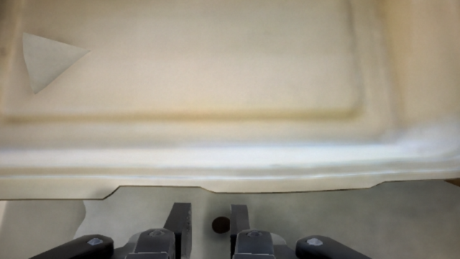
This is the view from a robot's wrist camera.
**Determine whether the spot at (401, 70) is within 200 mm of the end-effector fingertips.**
yep

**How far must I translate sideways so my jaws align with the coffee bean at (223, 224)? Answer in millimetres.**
5 mm to the right

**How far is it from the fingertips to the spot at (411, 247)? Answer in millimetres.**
91 mm

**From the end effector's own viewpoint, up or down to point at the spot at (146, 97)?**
up

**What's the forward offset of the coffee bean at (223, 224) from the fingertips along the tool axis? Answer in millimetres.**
12 mm

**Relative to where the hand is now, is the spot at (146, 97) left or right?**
left

